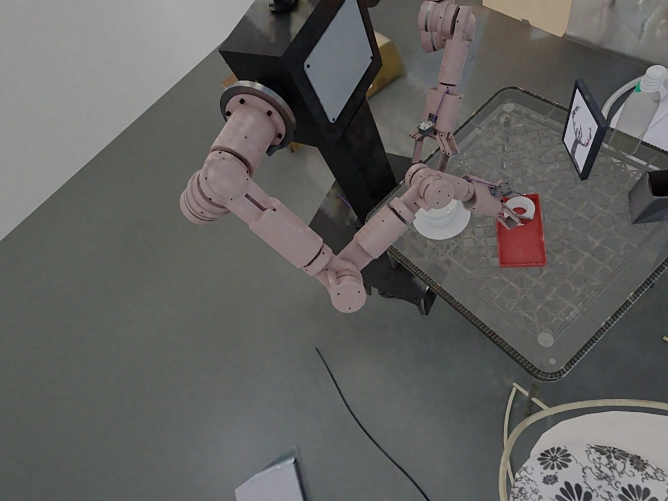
1. the depth at the gold wire chair near (523, 424)? Roughly is fine. Tell me briefly.
96 centimetres or so.
2. please estimate depth for the translucent bottle near (638, 108)
Roughly is fine. Tell me briefly.
86 centimetres, roughly.
3. What is the depth value of the white tape roll near (528, 206)? Roughly is fine. Answer in a sentence.
I'd say 97 centimetres.
4. how far the spot at pixel (660, 89) from the translucent bottle near (638, 108)
Roughly is fine. Tell me briefly.
81 centimetres
5. In terms of depth, which comes first from the camera: the spot at pixel (354, 154) or the spot at pixel (307, 71)? Tell me briefly.
Going with the spot at pixel (307, 71).
